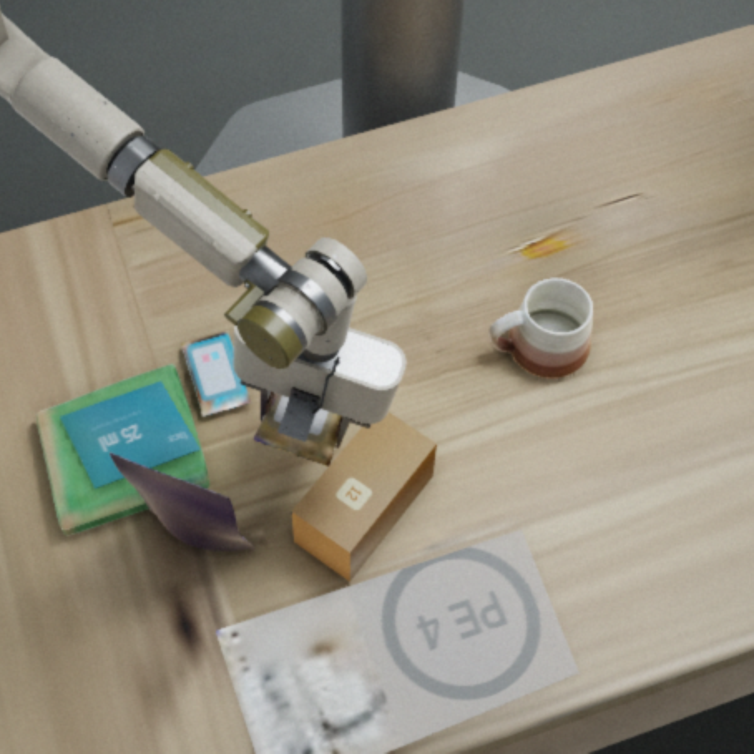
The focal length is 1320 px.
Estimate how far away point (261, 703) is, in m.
1.289
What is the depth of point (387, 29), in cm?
160.6
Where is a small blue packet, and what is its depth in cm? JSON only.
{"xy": [213, 377], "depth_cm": 145.9}
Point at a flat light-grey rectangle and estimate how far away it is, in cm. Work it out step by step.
Location: (454, 668)
Edge pixels: (242, 711), (552, 607)
Span in the image = √((552 - 242)² + (711 - 607)²) = 327 px
Actual span ≈ 32.8 cm
Depth = focal length · actual span / span in the image = 1320 · 32.8 / 327 = 132.4 cm
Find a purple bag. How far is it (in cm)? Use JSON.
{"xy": [160, 492], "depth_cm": 127.2}
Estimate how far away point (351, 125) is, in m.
1.810
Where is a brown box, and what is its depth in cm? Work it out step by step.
Location: (349, 509)
Edge pixels: (314, 555), (413, 428)
Span in the image = √((413 - 314)² + (555 - 428)²) = 161 px
Actual span ≈ 16.6 cm
Depth = focal length · actual span / span in the image = 1320 · 16.6 / 161 = 136.1 cm
